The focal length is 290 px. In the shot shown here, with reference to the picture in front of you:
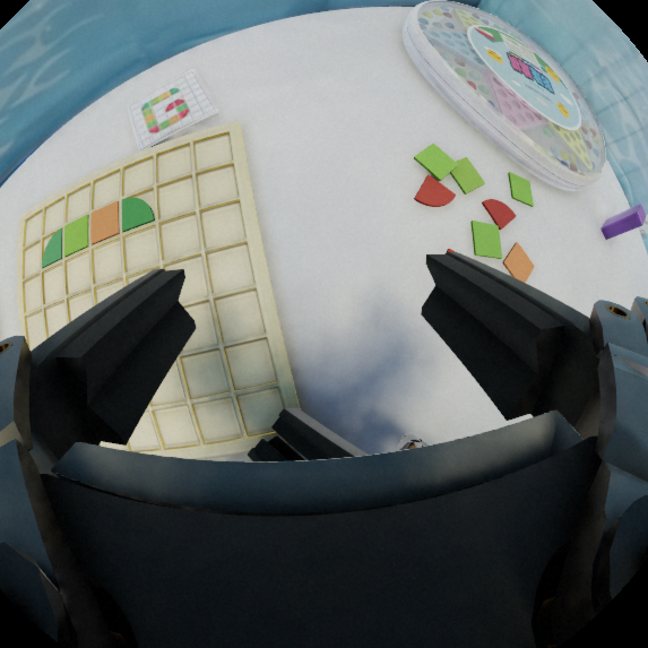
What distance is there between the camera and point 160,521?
0.59 inches

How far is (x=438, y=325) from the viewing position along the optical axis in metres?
0.084

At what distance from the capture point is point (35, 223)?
0.146 meters

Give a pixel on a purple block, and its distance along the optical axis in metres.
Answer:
[623,219], 0.172 metres

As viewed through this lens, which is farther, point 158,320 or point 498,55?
point 498,55

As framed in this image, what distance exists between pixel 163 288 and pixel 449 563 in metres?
0.080

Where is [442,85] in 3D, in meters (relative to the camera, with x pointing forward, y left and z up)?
(0.176, -0.108, 0.206)

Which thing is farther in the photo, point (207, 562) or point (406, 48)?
point (406, 48)

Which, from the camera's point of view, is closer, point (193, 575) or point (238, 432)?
point (193, 575)

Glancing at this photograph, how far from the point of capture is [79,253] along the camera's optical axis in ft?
0.492

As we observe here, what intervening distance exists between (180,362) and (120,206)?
0.119 metres

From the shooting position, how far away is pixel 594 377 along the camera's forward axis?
0.033 metres

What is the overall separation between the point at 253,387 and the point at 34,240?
22.5cm

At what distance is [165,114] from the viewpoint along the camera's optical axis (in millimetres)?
161

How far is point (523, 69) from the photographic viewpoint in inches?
6.75

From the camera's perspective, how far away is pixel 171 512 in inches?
0.63

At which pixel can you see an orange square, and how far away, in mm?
[101, 227], 152 mm

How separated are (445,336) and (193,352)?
0.138m

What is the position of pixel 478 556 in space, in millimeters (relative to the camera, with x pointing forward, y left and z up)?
(12, -10, -15)
